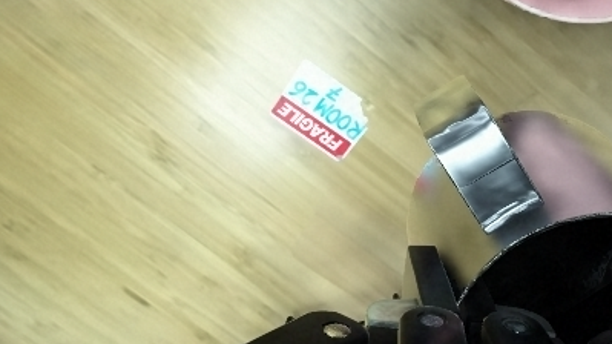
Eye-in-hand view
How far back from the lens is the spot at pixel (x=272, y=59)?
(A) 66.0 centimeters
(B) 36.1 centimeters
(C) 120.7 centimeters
B
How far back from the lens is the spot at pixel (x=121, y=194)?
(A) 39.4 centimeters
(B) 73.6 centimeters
A
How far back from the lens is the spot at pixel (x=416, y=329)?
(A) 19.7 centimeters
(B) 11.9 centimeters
B
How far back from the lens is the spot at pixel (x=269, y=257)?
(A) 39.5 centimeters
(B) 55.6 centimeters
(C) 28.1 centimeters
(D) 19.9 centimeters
A
